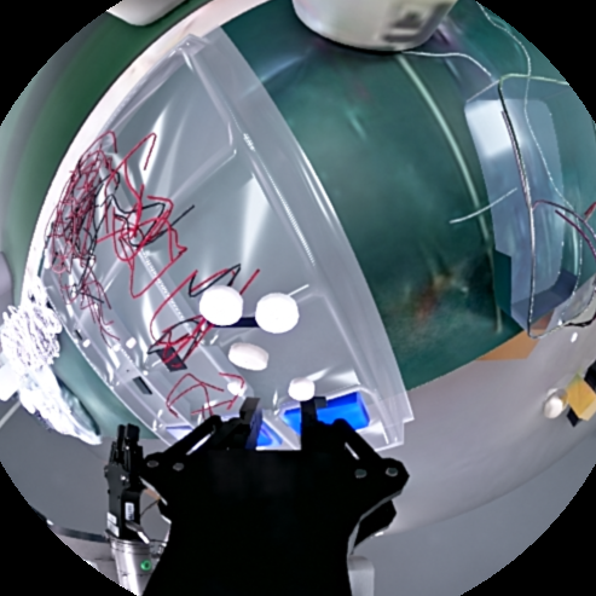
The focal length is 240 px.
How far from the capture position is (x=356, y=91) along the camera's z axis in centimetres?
10.2

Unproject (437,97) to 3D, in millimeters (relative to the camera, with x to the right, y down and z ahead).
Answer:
(90, -129, 94)

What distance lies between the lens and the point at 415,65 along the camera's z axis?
8.5cm

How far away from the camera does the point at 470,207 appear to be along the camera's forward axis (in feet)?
0.40

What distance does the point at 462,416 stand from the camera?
3.997 feet

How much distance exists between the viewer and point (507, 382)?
1.06 metres

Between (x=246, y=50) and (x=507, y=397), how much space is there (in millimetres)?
2059

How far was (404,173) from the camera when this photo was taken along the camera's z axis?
121 millimetres

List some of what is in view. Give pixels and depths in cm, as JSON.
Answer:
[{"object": "plastic bag", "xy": [56, 400], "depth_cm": 30.0}]

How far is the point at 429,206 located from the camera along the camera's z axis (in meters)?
0.13

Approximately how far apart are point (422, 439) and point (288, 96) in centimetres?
193.3

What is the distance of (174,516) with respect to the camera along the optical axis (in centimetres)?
3.7

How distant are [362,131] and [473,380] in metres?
1.51

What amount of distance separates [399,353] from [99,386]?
44.4 centimetres

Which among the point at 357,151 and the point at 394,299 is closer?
the point at 357,151

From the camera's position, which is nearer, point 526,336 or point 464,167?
point 464,167

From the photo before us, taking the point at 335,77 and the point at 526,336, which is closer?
the point at 335,77

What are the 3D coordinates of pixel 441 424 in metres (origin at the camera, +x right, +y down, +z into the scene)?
(0.998, 0.888, 1.264)
